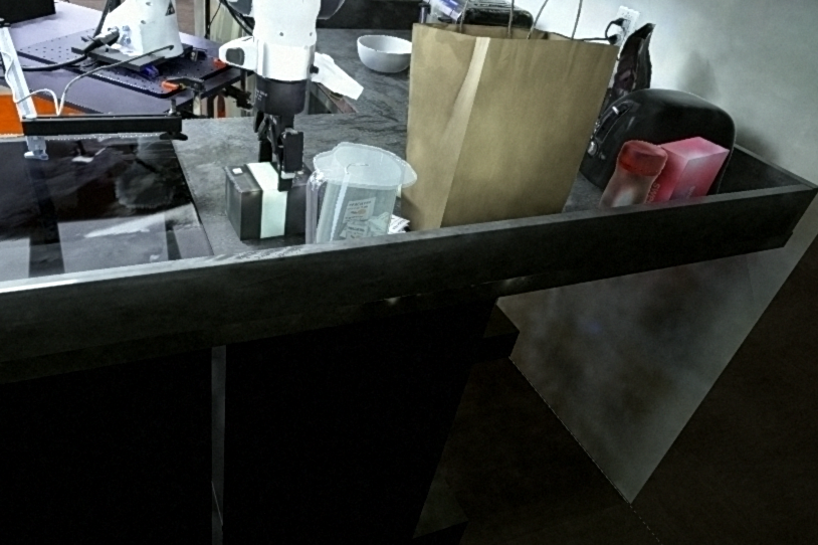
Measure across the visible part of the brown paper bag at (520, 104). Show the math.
Real size ≈ 29.9 cm
Edges: (409, 97), (599, 110)
Size in pixels = √((599 − 409)² + (110 − 97)²) = 190 px
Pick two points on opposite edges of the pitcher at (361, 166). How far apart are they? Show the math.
Real size ≈ 13.7 cm
Edges: (313, 159), (416, 174)
Size in pixels = √((416 − 313)² + (174 − 159)²) = 104 px
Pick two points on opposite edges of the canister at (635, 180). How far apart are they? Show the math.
Real size ≈ 6.1 cm
Edges: (614, 172), (650, 186)
Size in pixels = √((650 − 614)² + (186 − 172)²) = 39 px
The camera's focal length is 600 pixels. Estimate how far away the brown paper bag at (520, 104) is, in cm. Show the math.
Distance = focal length × real size ÷ size in pixels = 600 × 29.9 ÷ 190 = 94.4 cm
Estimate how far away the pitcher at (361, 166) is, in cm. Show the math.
Distance = focal length × real size ÷ size in pixels = 600 × 13.7 ÷ 104 = 79.0 cm
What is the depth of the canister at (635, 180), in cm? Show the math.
Distance = focal length × real size ÷ size in pixels = 600 × 6.1 ÷ 39 = 93.8 cm
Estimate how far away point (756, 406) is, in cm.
200.7
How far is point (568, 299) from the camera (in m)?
1.77
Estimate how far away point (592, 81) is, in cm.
91.0
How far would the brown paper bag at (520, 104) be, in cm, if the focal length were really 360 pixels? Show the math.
Distance = focal length × real size ÷ size in pixels = 360 × 29.9 ÷ 190 = 56.7 cm
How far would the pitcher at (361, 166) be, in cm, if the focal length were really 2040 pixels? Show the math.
Distance = focal length × real size ÷ size in pixels = 2040 × 13.7 ÷ 104 = 268.7 cm
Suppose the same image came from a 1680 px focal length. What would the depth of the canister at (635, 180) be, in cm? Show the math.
Distance = focal length × real size ÷ size in pixels = 1680 × 6.1 ÷ 39 = 262.8 cm
